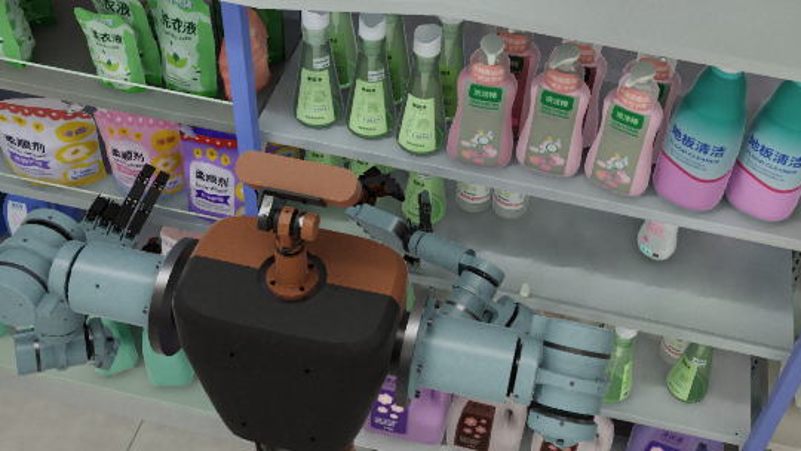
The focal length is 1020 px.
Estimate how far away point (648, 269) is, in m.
1.950
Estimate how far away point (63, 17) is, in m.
1.872
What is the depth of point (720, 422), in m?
2.067
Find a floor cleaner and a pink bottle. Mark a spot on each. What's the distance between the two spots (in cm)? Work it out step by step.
Floor cleaner: pixel (700, 120), depth ≈ 153.1 cm
Pink bottle: pixel (475, 135), depth ≈ 163.1 cm
Gap in the image plane ≈ 34.0 cm
Depth gap = 163.1 - 153.1 = 10.0 cm
Straight-line distance = √(gap in the image plane² + depth gap²) = √(34.0² + 10.0²) = 35.4 cm
